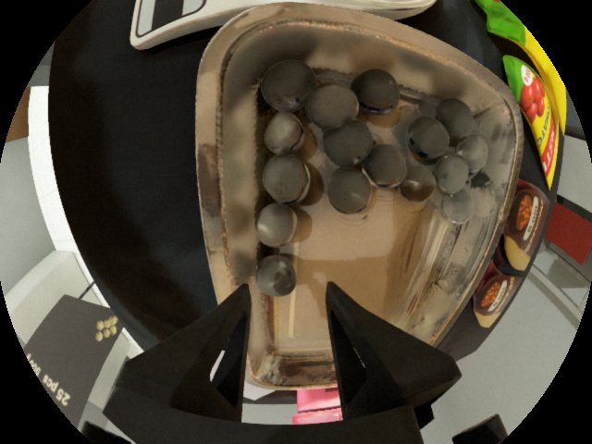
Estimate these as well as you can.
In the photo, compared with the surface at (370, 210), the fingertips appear lower.
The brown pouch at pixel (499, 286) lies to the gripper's right.
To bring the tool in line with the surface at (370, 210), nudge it right.
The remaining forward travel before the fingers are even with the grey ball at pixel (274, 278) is 2.4 cm.
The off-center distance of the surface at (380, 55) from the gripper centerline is 5.0 cm right.
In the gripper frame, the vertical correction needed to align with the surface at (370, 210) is 2.5 cm up.
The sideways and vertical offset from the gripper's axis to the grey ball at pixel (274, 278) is 0.9 cm left and 1.1 cm down.
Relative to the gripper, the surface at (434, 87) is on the right.
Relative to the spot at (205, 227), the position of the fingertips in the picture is lower.
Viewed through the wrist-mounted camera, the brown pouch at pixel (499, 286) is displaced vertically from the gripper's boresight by 6.7 cm down.
